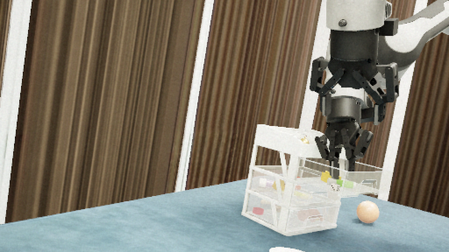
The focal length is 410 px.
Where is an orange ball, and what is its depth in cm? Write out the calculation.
Pixel: (366, 212)
Opposite edges: (367, 201), (367, 223)
Size in the image = 223 - 201 = 22 px
Real size: about 6.1 cm
Distance from the camera = focal length * real size / size in the image = 410 * 6.1 / 22 = 113.7 cm
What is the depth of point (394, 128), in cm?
194.1
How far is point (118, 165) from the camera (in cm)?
137.5
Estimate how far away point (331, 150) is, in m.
0.897
